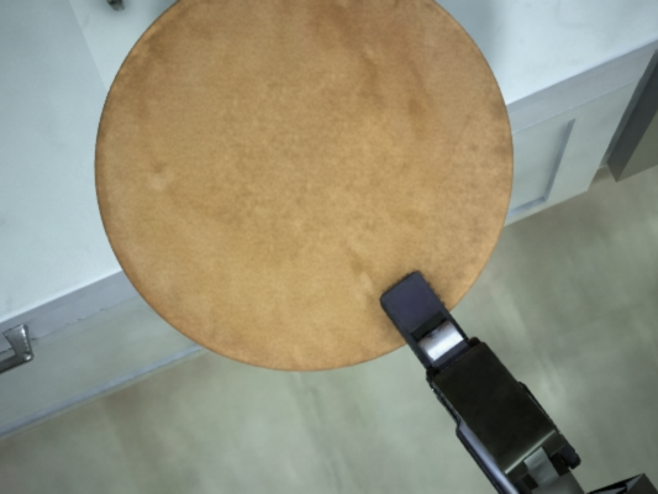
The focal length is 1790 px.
- 41cm: is pixel [161, 52] farther than that from the camera?
A: Yes
B: No
- A
- 400cm: is pixel [636, 461] farther than that from the camera?
A: Yes
B: No
- B
- 33cm: is pixel [209, 105] farther than that from the camera?
A: No
B: Yes
- B
- 170cm: is pixel [212, 94] farther than that from the camera?
A: Yes
B: No
- B
- 40cm: is pixel [466, 392] farther than that from the camera?
A: Yes
B: No
- A
